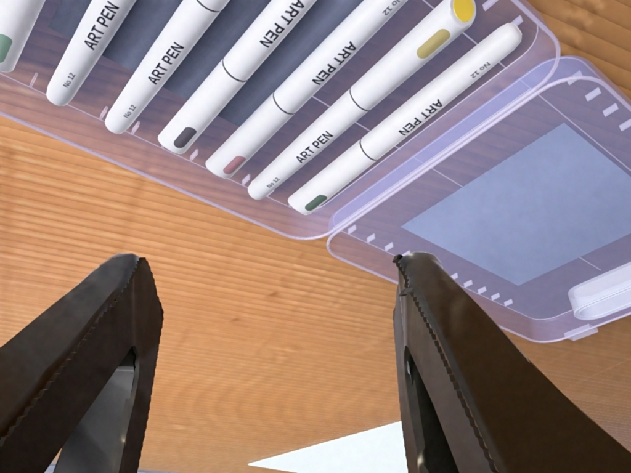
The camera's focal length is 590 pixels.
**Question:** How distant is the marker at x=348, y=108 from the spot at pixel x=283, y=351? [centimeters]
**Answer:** 27.4 centimeters.

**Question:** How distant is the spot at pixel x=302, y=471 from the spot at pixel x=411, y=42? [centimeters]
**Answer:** 69.8 centimeters.

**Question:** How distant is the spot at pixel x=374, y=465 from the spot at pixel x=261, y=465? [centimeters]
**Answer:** 14.9 centimeters.

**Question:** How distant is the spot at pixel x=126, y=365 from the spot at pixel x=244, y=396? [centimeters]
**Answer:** 48.9 centimeters.

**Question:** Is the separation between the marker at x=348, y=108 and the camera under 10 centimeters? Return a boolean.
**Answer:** False

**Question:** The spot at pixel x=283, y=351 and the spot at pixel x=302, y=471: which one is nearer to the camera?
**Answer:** The spot at pixel x=283, y=351.

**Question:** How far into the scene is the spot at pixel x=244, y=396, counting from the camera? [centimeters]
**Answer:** 54.9 centimeters.

